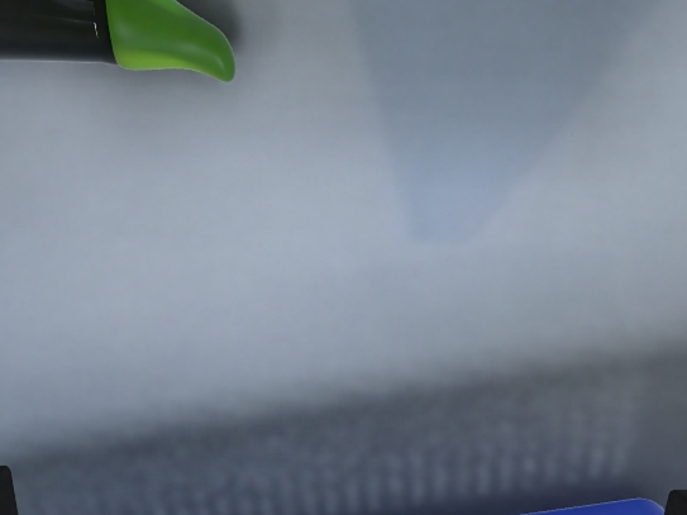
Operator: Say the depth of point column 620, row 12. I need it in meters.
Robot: 0.221 m
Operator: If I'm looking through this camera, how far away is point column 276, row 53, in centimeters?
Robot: 22.8 cm
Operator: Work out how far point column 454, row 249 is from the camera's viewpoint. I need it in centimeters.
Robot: 25.1 cm
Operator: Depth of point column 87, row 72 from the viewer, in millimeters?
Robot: 232 mm
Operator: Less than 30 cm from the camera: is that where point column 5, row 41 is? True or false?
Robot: true
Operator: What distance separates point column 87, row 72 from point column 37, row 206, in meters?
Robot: 0.045 m
